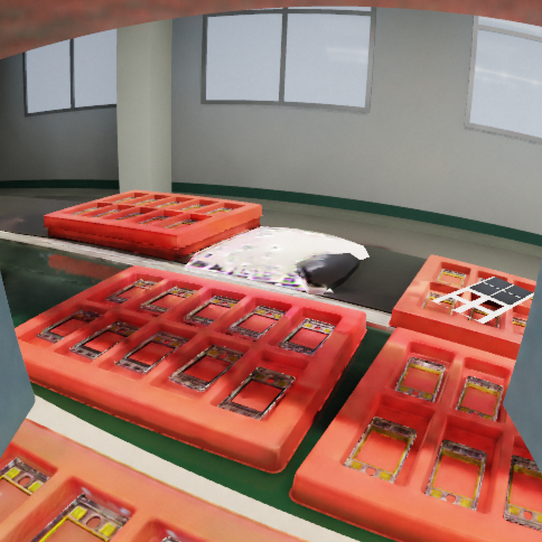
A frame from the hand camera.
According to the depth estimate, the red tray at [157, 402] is 0.452 m from the camera.
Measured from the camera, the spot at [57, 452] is 0.320 m away.
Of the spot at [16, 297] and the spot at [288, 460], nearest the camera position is the spot at [288, 460].
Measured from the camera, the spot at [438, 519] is 0.319 m away.
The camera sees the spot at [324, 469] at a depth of 0.372 m.
